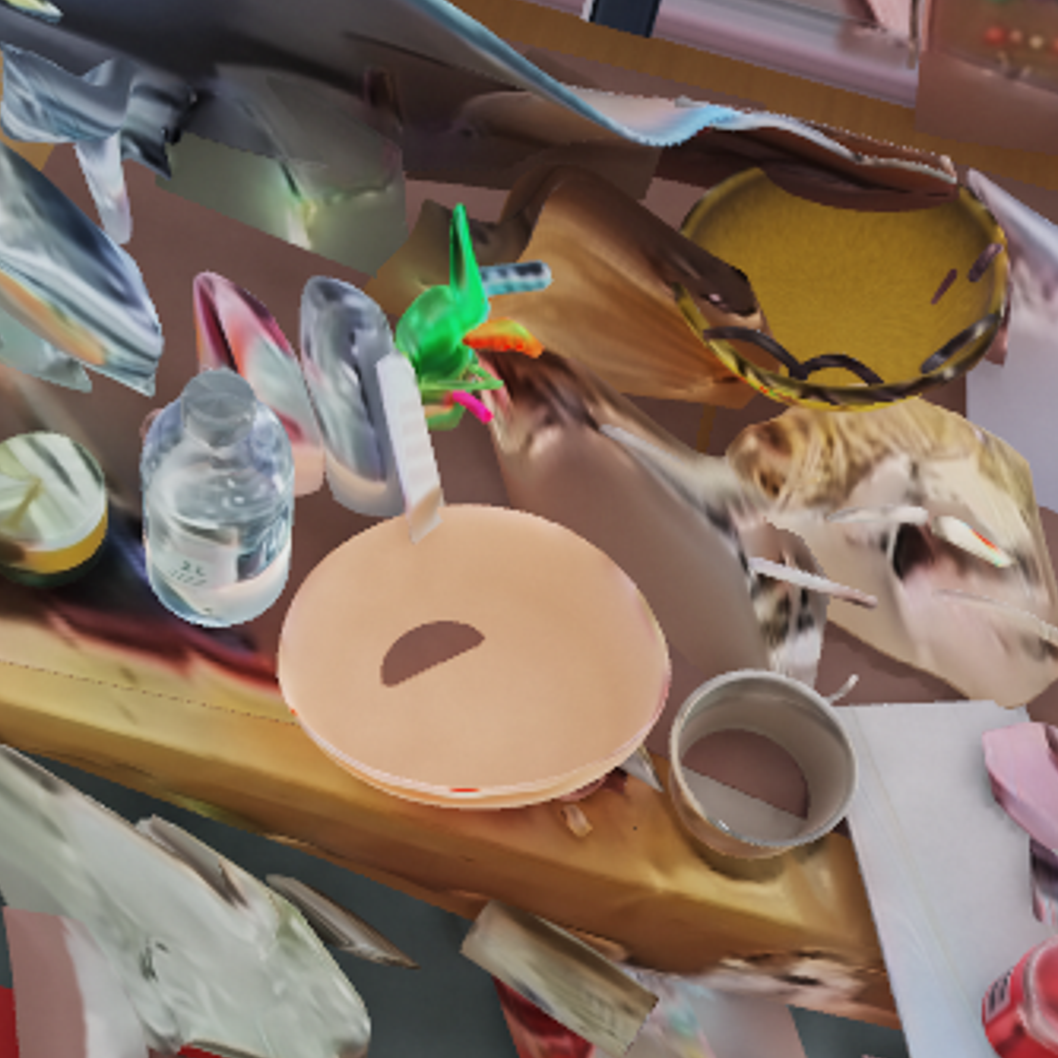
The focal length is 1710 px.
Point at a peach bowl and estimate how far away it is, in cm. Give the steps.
Position in the image: (590, 695)
Edge pixels: (278, 655), (668, 655)
Apparent size = 668 - 278 = 390 px
Physical size ≈ 20.5 cm
Depth = focal length · physical size / apparent size = 1710 · 20.5 / 390 = 89.9 cm
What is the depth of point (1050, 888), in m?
0.902
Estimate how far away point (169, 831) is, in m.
0.943
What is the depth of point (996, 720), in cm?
95.9
